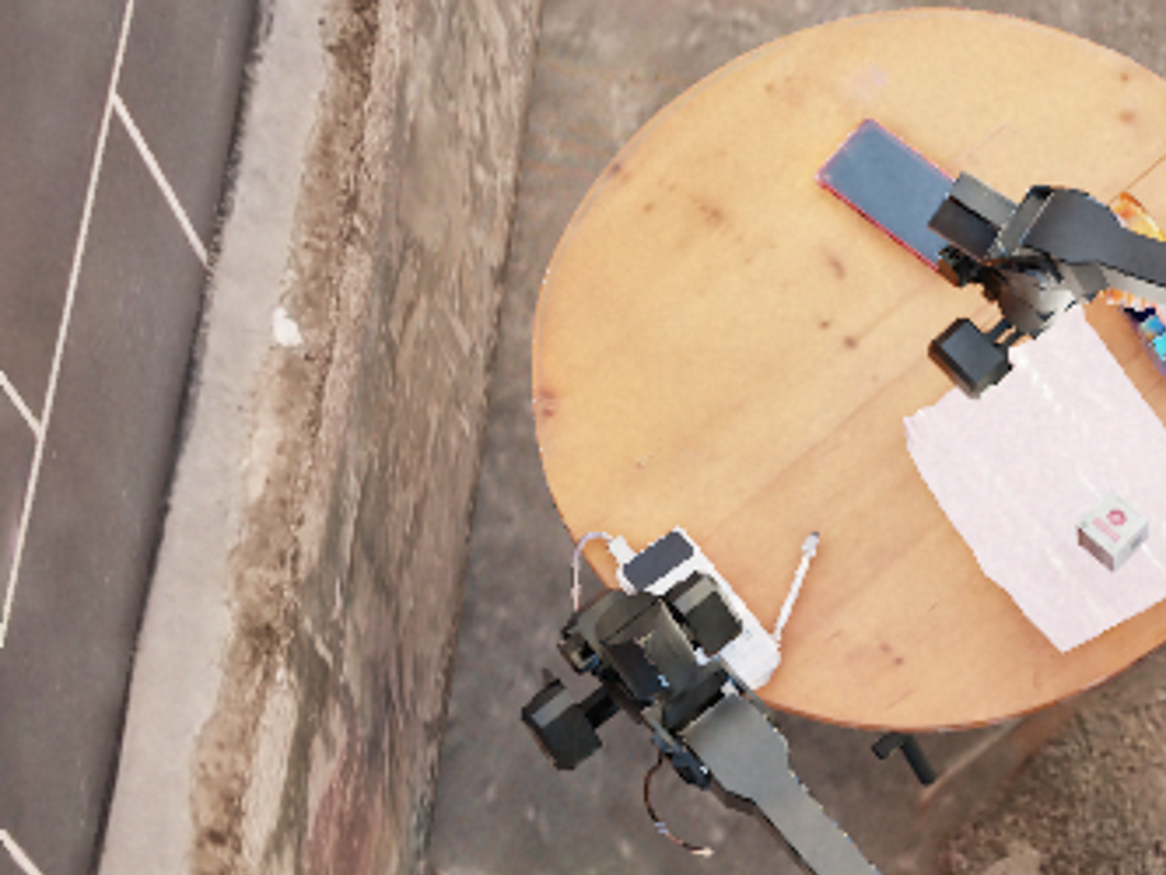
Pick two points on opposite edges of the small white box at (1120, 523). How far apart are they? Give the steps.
Actual span ≈ 5.9 cm
Edges: (1089, 555), (1137, 507)
Span in pixels = √((1137 - 1089)² + (555 - 507)²) = 68 px
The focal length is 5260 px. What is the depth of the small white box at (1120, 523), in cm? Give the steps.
Depth = focal length × actual span / span in pixels = 5260 × 5.9 / 68 = 456.4 cm
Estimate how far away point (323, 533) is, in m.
4.60
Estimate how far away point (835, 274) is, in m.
4.58
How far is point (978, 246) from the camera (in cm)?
427.5
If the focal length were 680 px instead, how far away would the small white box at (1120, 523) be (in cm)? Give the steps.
Depth = focal length × actual span / span in pixels = 680 × 5.9 / 68 = 59.0 cm
